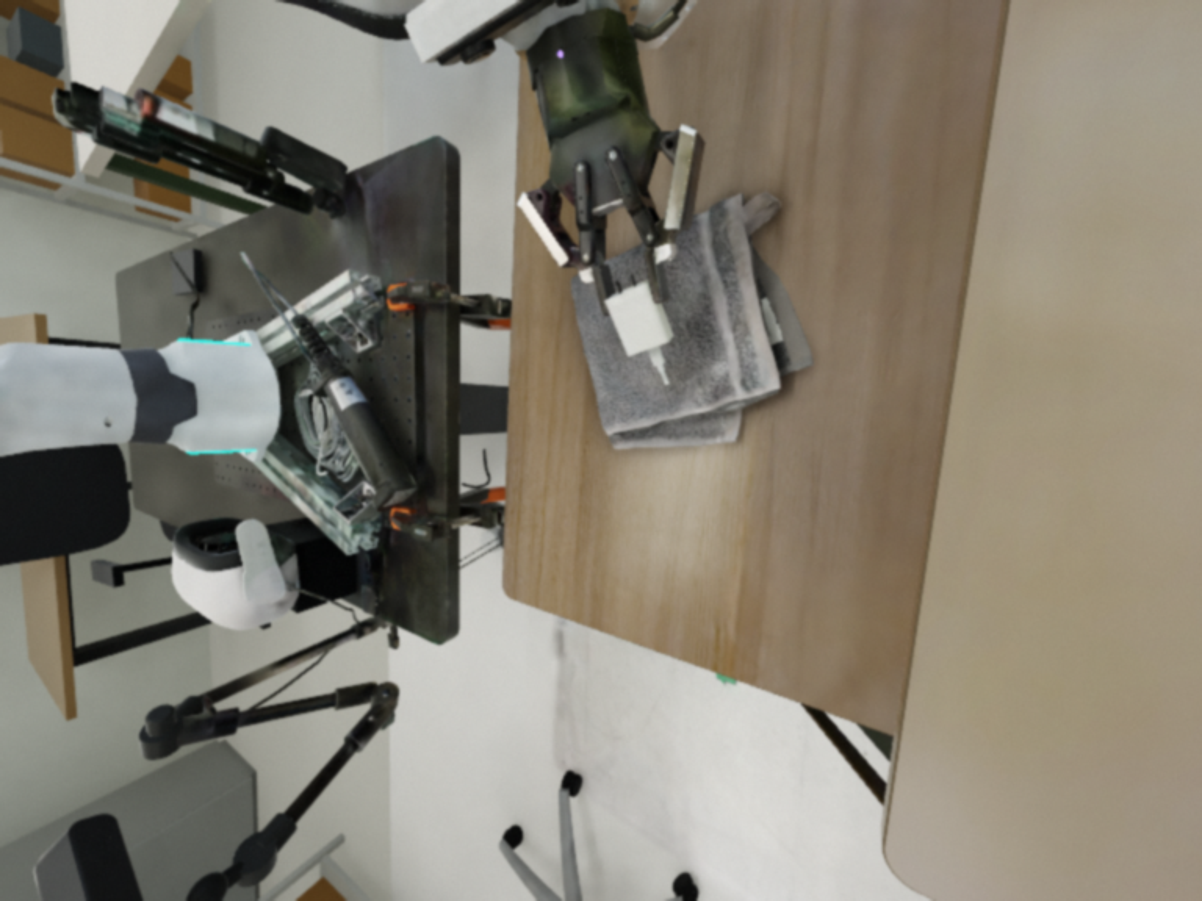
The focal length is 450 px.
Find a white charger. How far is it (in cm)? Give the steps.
Pixel: (647, 319)
Opposite edges: (627, 289), (667, 384)
Apparent size = √((667 - 627)² + (384 - 289)²) = 103 px
True size ≈ 8.4 cm
Depth = focal length × true size / apparent size = 450 × 8.4 / 103 = 36.7 cm
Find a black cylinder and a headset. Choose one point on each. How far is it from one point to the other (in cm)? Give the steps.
Black cylinder: pixel (352, 409), depth ≈ 51.9 cm
Headset: pixel (215, 562), depth ≈ 48.7 cm
Gap across the image ≈ 21.6 cm
Depth gap = 51.9 - 48.7 = 3.2 cm
Distance = √(gap across the image² + depth gap²) = √(21.6² + 3.2²) = 21.8 cm
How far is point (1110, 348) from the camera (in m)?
0.186
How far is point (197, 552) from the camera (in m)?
0.504
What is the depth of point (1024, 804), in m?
0.210
